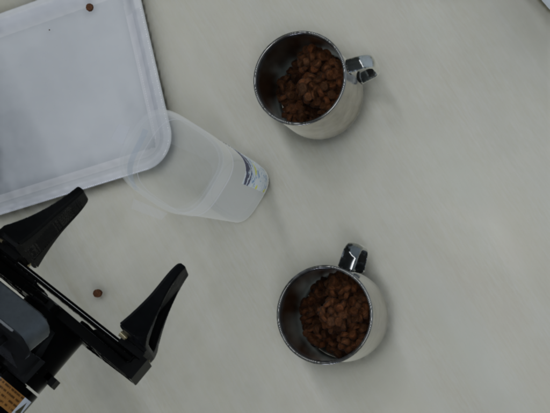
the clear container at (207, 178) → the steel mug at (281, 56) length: 0.132 metres
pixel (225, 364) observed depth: 1.013 metres
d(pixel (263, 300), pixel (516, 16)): 0.337 metres
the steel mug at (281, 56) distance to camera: 0.984 metres
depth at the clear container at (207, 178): 1.026 metres
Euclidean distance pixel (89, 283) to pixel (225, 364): 0.156 metres
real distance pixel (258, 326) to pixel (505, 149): 0.270 metres
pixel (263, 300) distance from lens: 1.010 metres
